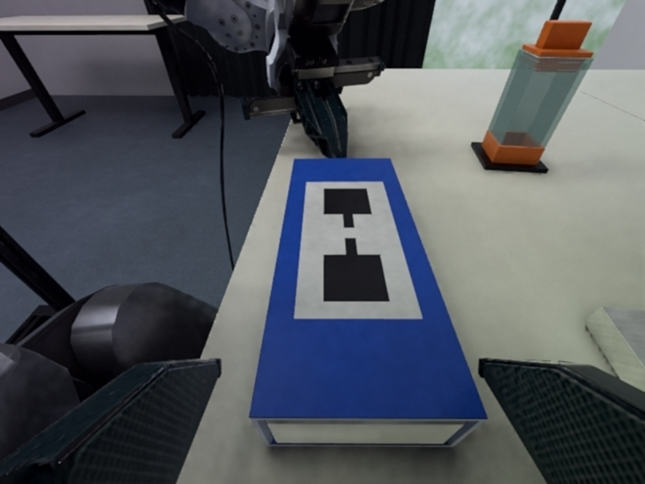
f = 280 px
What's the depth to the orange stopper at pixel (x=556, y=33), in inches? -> 7.2 in
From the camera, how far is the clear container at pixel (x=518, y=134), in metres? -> 0.217 m
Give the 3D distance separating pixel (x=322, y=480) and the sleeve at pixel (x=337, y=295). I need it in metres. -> 0.058 m
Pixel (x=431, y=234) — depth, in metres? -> 0.175 m
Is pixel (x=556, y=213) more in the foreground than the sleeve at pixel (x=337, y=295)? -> no
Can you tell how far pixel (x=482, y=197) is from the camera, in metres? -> 0.205 m
